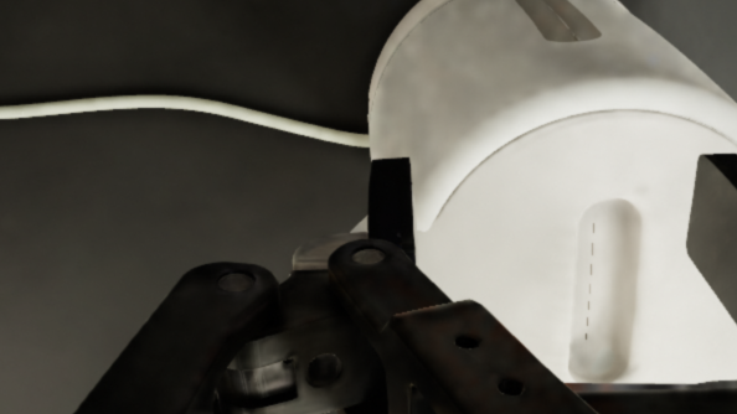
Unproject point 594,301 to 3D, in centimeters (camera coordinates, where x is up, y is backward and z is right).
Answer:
(-2.8, -25.7, 6.7)

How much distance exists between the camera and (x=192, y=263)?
17.64 inches

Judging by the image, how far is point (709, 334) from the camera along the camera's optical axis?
9.93 inches

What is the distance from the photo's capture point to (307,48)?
1.322ft

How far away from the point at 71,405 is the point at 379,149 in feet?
0.887

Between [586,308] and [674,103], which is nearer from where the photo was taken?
[674,103]

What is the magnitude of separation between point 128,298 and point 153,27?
14.5 cm

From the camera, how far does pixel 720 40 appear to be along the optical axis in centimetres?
39.8

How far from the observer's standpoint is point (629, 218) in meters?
0.244

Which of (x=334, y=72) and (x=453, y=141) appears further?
(x=334, y=72)

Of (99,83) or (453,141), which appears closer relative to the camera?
(453,141)

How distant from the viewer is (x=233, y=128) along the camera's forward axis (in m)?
0.419

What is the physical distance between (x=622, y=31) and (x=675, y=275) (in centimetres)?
8.1

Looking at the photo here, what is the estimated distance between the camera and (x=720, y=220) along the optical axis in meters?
0.154

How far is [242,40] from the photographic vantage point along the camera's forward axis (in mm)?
402

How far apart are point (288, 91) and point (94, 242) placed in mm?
130

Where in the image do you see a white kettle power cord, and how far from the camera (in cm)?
[117,101], 40.8 cm

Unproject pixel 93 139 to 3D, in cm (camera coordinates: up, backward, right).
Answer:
(3.3, -42.2, -13.4)
